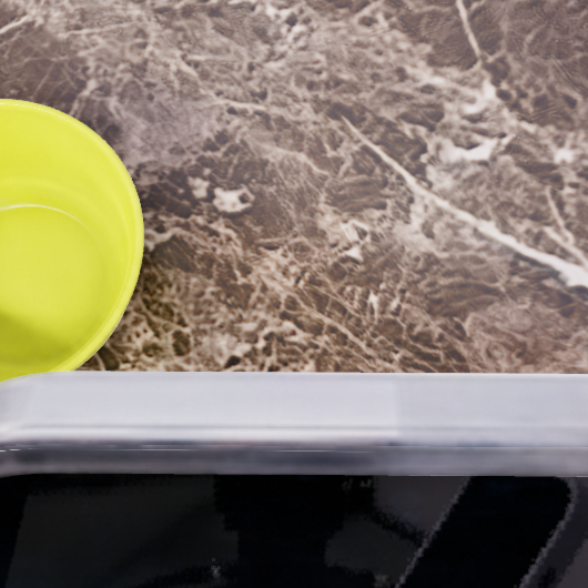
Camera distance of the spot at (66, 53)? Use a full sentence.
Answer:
Measured from the camera, the spot at (66, 53) is 37.4 cm away.
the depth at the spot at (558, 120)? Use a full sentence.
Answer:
Judging by eye, the spot at (558, 120) is 36.1 cm from the camera.
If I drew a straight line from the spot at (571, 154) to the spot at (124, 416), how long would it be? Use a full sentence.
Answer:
As the crow flies, the spot at (571, 154) to the spot at (124, 416) is 32.4 cm.
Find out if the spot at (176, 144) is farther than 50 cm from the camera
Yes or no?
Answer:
No.
